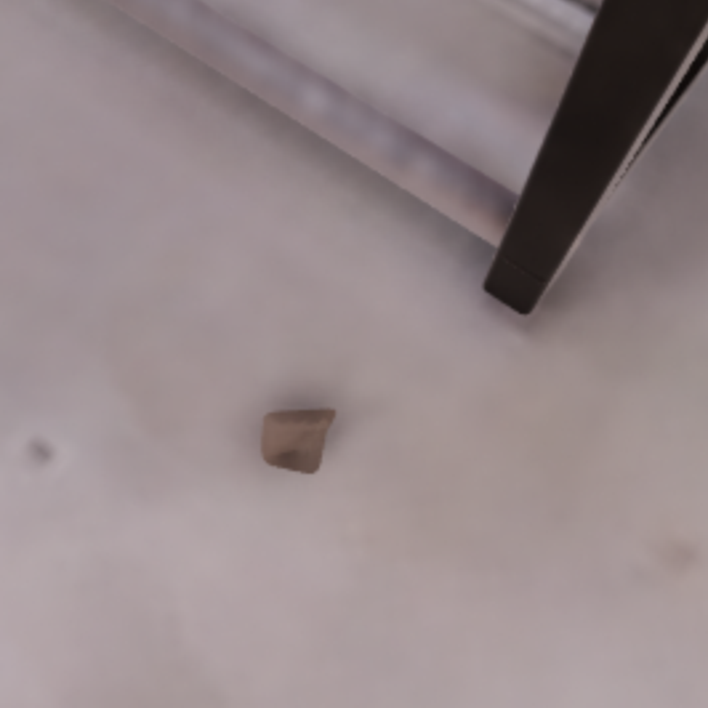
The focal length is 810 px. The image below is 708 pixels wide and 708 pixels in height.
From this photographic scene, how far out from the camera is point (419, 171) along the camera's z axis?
0.18 metres

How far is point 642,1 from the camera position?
0.346 ft

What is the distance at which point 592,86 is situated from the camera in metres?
0.12

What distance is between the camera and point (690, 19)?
104mm

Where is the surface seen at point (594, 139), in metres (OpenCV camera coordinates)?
(0.037, -0.033, 0.130)

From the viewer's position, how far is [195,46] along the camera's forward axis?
19.1 centimetres

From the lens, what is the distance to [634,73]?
0.12 metres

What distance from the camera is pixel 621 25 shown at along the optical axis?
110 mm

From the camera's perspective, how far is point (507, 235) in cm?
16.8

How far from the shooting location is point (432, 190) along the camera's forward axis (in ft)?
0.58
